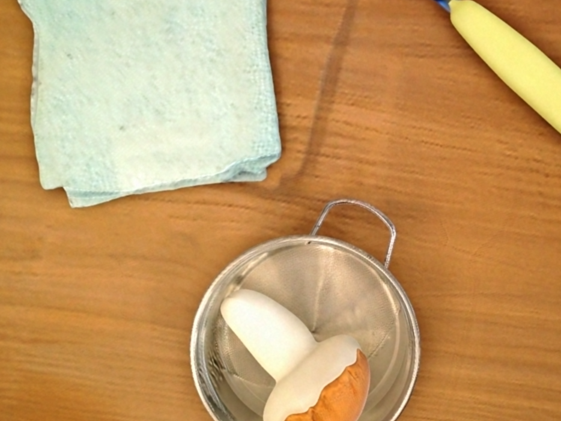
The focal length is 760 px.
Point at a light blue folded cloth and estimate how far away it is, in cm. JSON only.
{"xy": [185, 53], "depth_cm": 35.2}
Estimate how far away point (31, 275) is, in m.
0.36
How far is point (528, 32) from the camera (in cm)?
35.9
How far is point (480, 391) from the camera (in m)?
0.36
